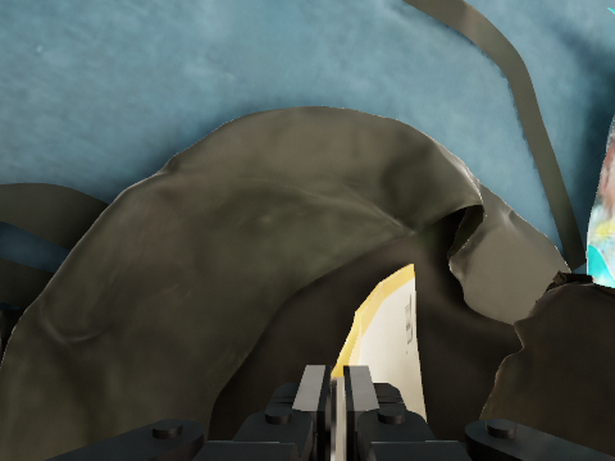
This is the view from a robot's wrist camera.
Is it the surface at <477, 199> or the surface at <578, 238> that's closer to the camera?
[1] the surface at <578, 238> [2] the surface at <477, 199>
2
Find which of the surface at <274, 223> and the surface at <549, 263> lies farther from the camera.
[1] the surface at <549, 263> [2] the surface at <274, 223>
1
Quick one: depth of the surface at <0, 420>?
[1] 0.216 m [2] 0.067 m [3] 0.388 m [4] 0.120 m
1
